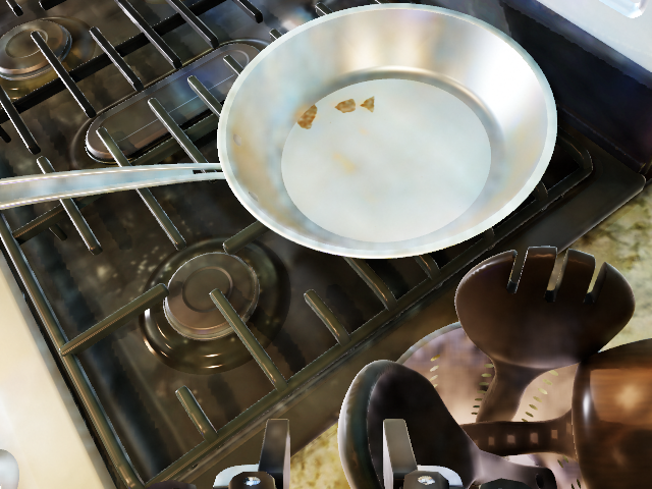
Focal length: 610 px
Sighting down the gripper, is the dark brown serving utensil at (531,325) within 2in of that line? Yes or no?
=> no
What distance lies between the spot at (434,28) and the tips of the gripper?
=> That's about 45cm.
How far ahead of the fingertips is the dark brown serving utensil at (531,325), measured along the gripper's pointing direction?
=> 4cm along the approach axis.
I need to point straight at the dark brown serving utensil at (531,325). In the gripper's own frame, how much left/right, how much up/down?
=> It's 8cm right and 3cm up in the gripper's frame.
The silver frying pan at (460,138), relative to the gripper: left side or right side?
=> Easy: right.
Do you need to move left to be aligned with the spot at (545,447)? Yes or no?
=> no
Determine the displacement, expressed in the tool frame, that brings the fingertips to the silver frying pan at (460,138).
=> Go 11cm right, 12cm up and 34cm forward.
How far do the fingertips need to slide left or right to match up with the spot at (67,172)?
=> That's 20cm left.
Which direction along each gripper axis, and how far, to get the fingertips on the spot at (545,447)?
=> Measured from the fingertips in the gripper frame, the spot at (545,447) lies 11cm right, 5cm down and 10cm forward.
